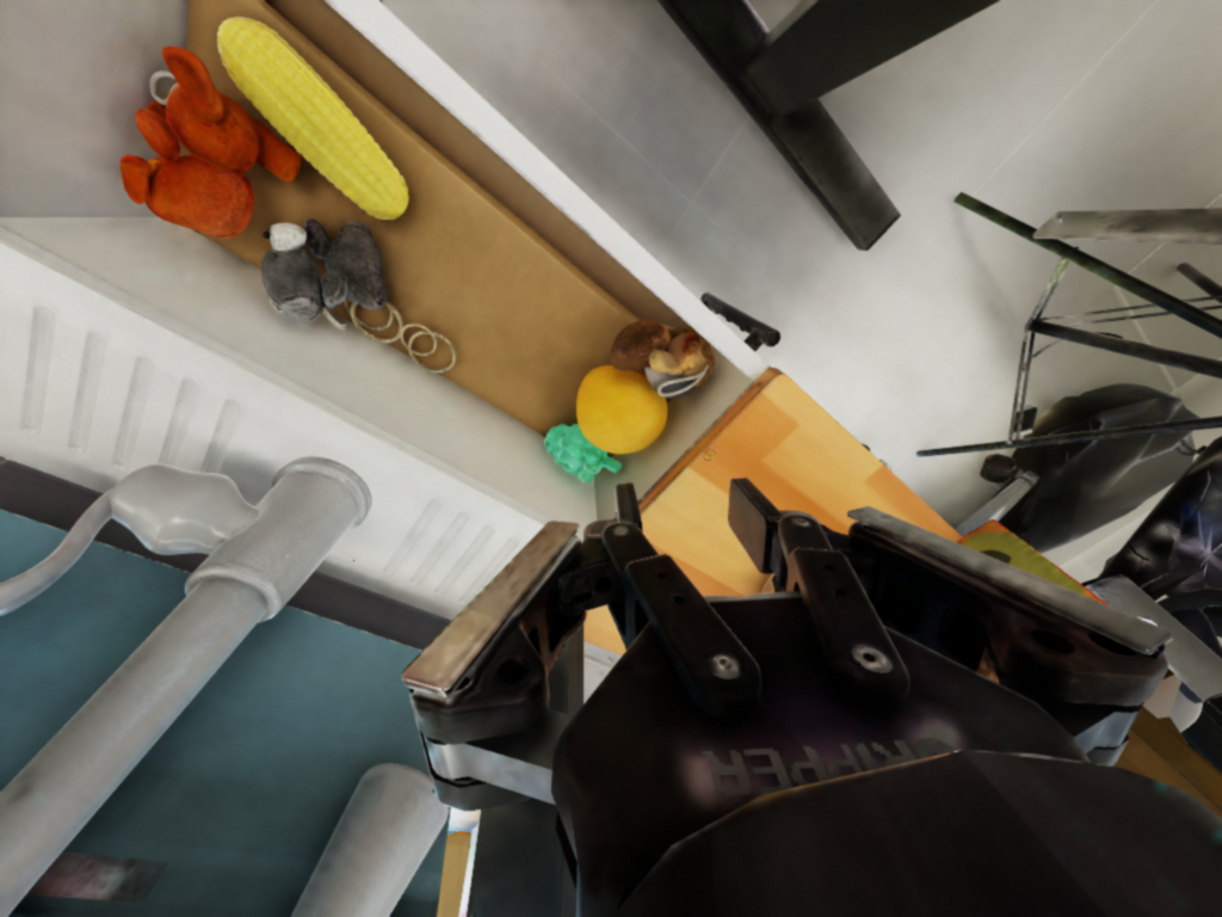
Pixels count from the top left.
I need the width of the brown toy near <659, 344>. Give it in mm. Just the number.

41

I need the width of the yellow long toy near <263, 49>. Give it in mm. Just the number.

33

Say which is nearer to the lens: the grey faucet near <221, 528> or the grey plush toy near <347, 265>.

grey faucet

